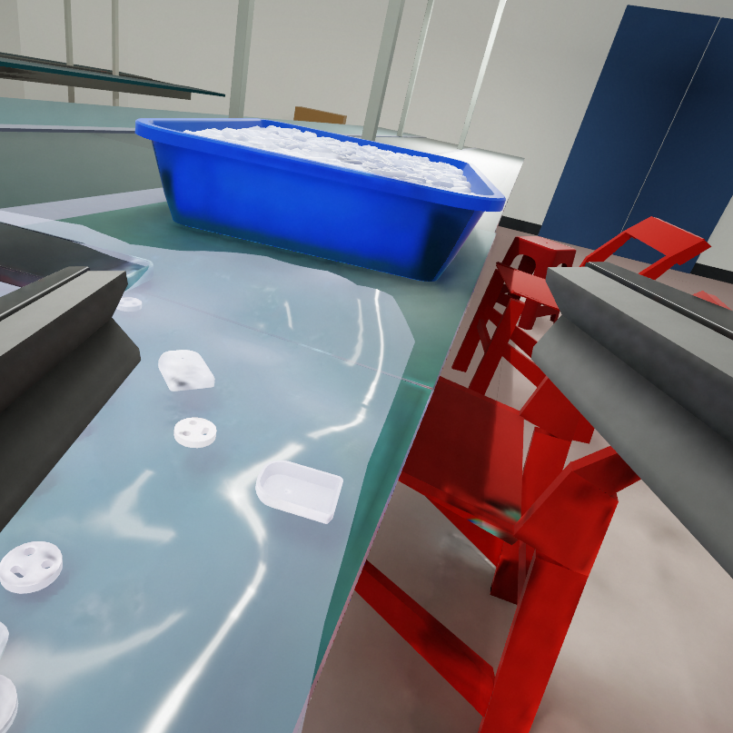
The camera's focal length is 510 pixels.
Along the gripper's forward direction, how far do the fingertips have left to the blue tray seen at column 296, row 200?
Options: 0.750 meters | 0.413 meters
0.413 meters
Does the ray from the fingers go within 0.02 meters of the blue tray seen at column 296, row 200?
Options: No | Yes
No
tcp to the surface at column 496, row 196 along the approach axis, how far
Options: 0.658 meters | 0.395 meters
0.395 meters
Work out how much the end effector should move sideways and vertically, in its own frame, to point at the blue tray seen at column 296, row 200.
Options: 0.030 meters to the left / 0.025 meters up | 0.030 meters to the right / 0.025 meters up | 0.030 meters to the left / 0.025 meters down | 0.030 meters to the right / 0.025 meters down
0.030 meters to the left / 0.025 meters down
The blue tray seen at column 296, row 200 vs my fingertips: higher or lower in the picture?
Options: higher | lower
higher
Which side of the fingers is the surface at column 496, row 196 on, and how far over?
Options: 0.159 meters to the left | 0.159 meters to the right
0.159 meters to the right
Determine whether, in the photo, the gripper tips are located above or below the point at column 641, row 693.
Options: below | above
above
